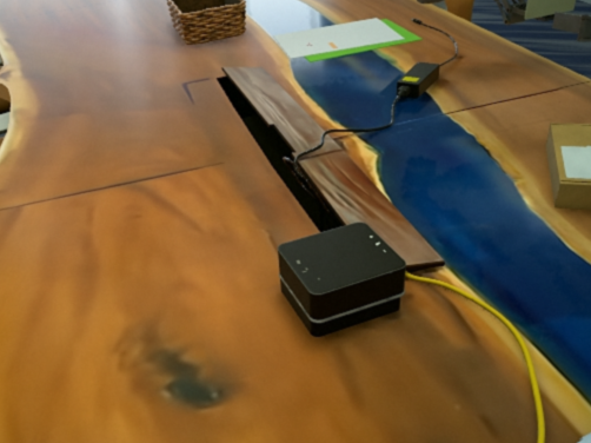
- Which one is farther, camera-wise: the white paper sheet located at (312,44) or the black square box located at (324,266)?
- The white paper sheet
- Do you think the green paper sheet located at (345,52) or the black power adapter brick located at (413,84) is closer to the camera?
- The black power adapter brick
